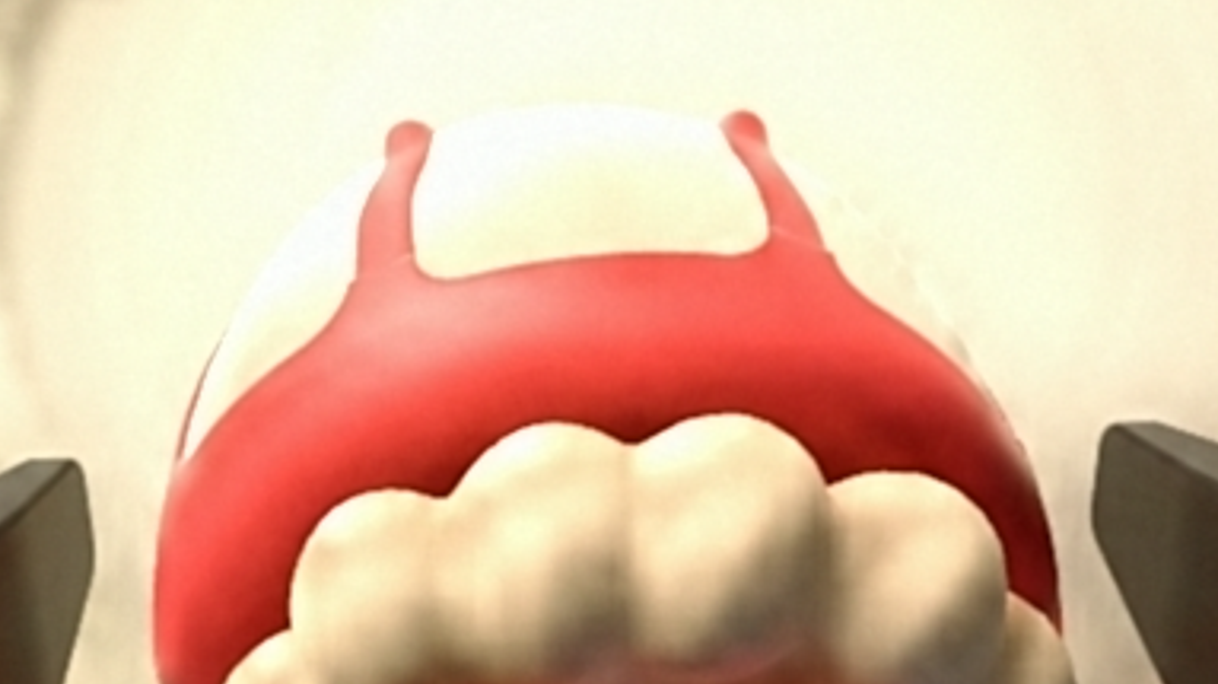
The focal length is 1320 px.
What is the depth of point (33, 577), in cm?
9.5
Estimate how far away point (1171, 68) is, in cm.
16.0
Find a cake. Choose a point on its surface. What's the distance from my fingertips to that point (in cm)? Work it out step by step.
Where the fingertips would meet: pixel (597, 500), depth ≈ 11.0 cm
Cake: pixel (618, 590), depth ≈ 7.0 cm
Forward = object depth - fingertip depth = 7.0 - 11.0 = -4.0 cm
Right of the fingertips ≈ -0.1 cm
Down from the fingertips ≈ -0.3 cm
Straight-line distance = √(forward² + right² + down²) = √((-4.0)² + (-0.1)² + (-0.3)²) = 4.0 cm
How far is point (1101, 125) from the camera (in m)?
0.159
